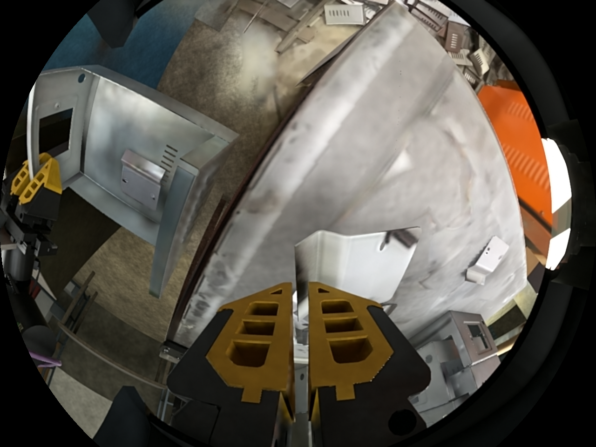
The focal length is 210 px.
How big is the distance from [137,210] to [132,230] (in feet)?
0.117

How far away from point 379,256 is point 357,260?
1.1cm

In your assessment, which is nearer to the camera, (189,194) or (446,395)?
(189,194)

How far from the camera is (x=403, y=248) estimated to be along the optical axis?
0.090 meters

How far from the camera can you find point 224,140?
14.1cm

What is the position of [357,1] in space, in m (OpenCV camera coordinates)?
(0.237, -0.880, 0.445)

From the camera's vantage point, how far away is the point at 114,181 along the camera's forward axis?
18.5 centimetres

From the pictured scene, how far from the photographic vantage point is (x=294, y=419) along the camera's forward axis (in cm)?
5.4

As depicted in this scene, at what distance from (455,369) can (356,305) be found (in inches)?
18.69

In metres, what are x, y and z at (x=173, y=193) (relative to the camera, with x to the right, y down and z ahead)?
(-0.069, -0.017, 0.100)

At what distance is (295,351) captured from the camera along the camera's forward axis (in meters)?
0.247

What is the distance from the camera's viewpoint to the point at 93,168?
6.69 inches

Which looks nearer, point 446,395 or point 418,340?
point 446,395

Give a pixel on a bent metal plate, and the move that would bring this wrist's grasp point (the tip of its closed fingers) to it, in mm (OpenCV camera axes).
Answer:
[144, 181], offset (-176, -79, 91)

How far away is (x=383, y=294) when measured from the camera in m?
0.112

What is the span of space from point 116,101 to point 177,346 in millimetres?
380

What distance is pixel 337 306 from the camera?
72mm

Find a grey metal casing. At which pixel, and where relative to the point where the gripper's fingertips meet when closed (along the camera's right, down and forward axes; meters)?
(141,109), offset (-0.160, -0.146, 0.049)

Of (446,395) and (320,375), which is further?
(446,395)
